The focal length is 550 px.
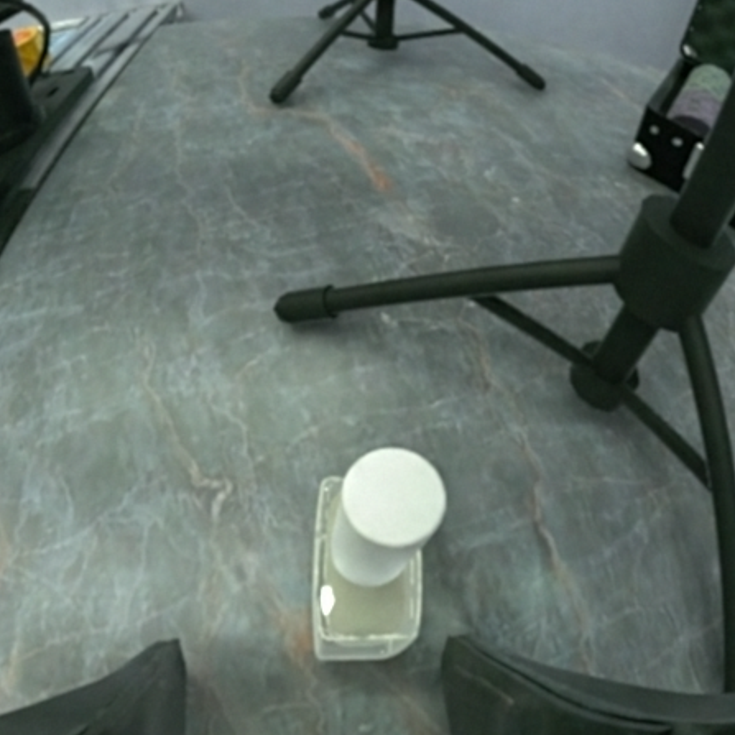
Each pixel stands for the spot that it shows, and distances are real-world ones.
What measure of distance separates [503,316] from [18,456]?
151mm

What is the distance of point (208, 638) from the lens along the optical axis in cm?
11.8

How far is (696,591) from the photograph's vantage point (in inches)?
5.38

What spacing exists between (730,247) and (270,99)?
9.83 inches

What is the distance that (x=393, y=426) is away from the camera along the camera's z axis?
16.2cm

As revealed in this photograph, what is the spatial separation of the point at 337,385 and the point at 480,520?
59mm

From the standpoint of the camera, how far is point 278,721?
108 millimetres

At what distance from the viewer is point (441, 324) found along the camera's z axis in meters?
0.190

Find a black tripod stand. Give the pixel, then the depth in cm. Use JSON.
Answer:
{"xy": [666, 262], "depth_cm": 11.4}

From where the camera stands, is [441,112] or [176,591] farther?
[441,112]

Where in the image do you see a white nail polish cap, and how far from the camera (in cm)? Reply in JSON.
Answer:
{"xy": [388, 495], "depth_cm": 7.8}

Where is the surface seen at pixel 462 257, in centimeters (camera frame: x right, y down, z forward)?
(3.8, -4.4, 21.4)

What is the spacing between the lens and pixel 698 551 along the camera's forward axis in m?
0.145

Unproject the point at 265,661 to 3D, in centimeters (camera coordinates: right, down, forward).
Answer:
(-2.3, 7.0, 11.7)

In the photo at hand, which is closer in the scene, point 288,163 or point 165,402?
point 165,402

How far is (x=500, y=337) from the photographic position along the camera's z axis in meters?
0.189

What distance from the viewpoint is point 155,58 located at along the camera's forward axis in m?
0.347

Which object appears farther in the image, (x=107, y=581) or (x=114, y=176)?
(x=114, y=176)

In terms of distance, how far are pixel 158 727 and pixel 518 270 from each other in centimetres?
13.2
